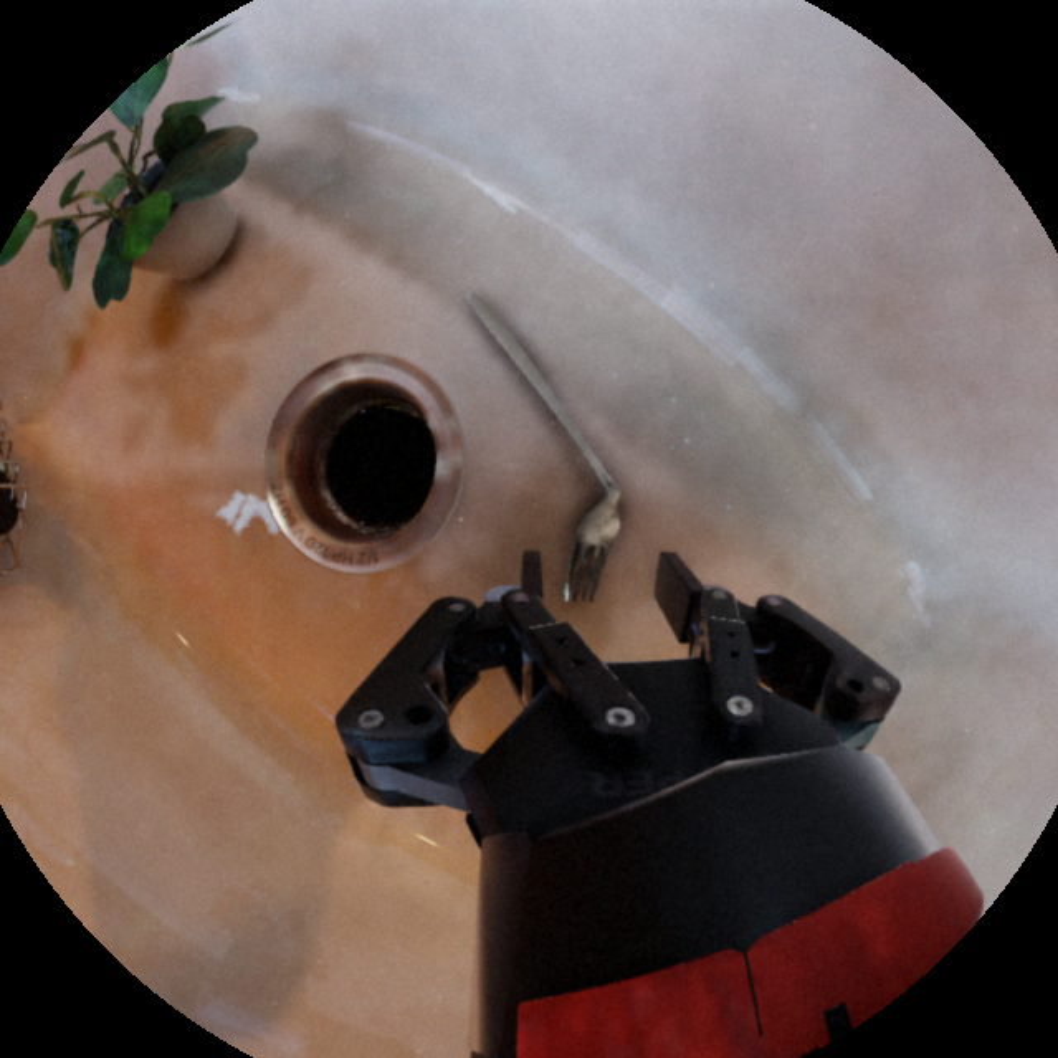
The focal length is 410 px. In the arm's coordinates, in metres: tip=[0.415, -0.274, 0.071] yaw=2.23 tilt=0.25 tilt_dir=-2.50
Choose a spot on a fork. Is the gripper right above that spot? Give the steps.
Fork: pixel (597, 521)
Going straight down, the gripper lands at: (587, 559)
Error right in the picture ≈ 0.003 m
Error up in the picture ≈ 0.020 m
Picture right, in the arm's axes = (cos(yaw), sin(yaw)) = (cos(2.23), sin(2.23)) = (-0.612, 0.790)
Picture up, in the arm's axes = (-sin(yaw), cos(yaw)) = (-0.790, -0.612)
Move = error right × picture right + error up × picture up = 0.003 × (-0.612, 0.790) + 0.020 × (-0.790, -0.612) = (-0.018, -0.010) m
New position = tip + move = (0.415, -0.274) + (-0.018, -0.010) = (0.397, -0.284) m
Length of the move = √((-0.018)² + (-0.010)²) = 0.021 m
Lined up (within 0.02 m)? 0.021 ≥ 0.02, so no
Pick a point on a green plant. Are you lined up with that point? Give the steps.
Green plant: pixel (192, 230)
Going straight down, the gripper lands at: (587, 559)
Error right in the picture ≈ -0.222 m
Error up in the picture ≈ 0.184 m
Picture right, in the arm's axes = (cos(yaw), sin(yaw)) = (cos(2.23), sin(2.23)) = (-0.612, 0.790)
Picture up, in the arm's axes = (-sin(yaw), cos(yaw)) = (-0.790, -0.612)
Move = error right × picture right + error up × picture up = -0.222 × (-0.612, 0.790) + 0.184 × (-0.790, -0.612) = (-0.009, -0.288) m
New position = tip + move = (0.415, -0.274) + (-0.009, -0.288) = (0.406, -0.562) m
Length of the move = √((-0.009)² + (-0.288)²) = 0.288 m
Lined up (within 0.02 m)? 0.288 ≥ 0.02, so no
